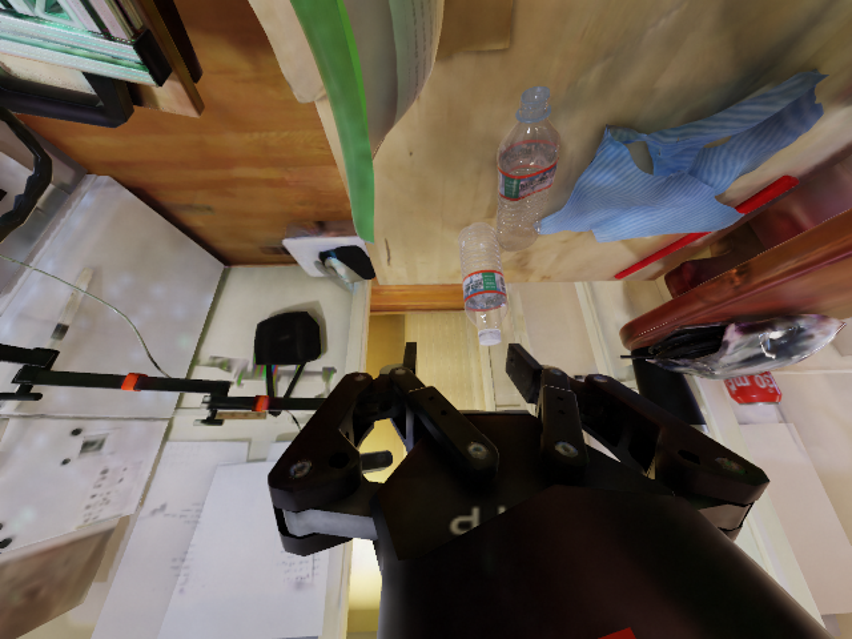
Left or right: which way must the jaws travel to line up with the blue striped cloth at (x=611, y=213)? I'm going with right.
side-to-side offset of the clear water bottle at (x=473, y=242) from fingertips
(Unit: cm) My estimate is 5.7 cm right.
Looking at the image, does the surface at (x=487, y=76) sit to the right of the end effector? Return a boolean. true
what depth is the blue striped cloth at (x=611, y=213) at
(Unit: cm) Around 37.0 cm.
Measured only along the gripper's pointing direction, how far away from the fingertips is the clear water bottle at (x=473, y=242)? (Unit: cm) 24.8 cm or so.
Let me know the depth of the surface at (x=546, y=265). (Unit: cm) About 52.7 cm.
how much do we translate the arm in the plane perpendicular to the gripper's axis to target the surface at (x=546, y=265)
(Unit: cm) Move the gripper 24.1 cm right and 2.1 cm up.
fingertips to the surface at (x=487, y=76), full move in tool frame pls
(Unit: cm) In the gripper frame, the offset from the fingertips to the surface at (x=487, y=76) is 3.9 cm right, 22.1 cm up and 13.9 cm forward.
